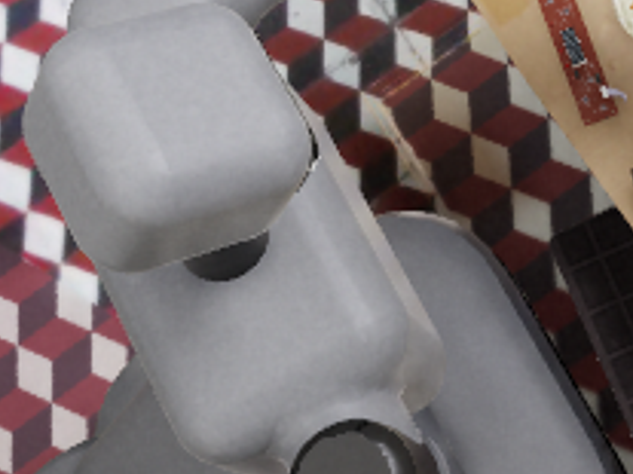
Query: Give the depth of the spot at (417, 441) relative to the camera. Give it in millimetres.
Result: Approximately 1397 mm.
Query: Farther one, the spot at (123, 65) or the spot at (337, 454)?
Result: The spot at (337, 454).
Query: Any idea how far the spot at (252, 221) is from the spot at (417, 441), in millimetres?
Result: Approximately 282 mm.
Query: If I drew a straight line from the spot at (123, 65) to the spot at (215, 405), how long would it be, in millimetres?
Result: Approximately 330 mm.
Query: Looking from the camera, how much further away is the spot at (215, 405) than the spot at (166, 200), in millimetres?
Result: Approximately 256 mm.
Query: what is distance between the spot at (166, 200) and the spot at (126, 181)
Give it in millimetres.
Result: Approximately 26 mm.
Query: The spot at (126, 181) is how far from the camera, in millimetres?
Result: Approximately 1124 mm.
